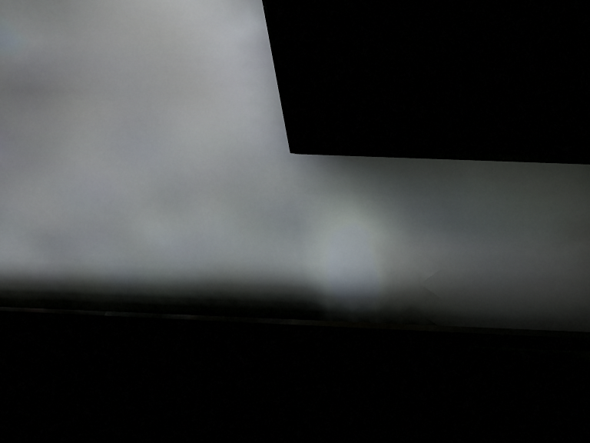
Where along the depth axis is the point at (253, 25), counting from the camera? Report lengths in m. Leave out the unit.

3.68

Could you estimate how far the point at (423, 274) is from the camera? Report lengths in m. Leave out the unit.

4.03

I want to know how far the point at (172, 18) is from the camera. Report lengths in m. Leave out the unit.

3.70

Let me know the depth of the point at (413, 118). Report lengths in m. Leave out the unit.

3.73

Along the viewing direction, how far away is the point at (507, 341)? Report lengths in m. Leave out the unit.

4.10

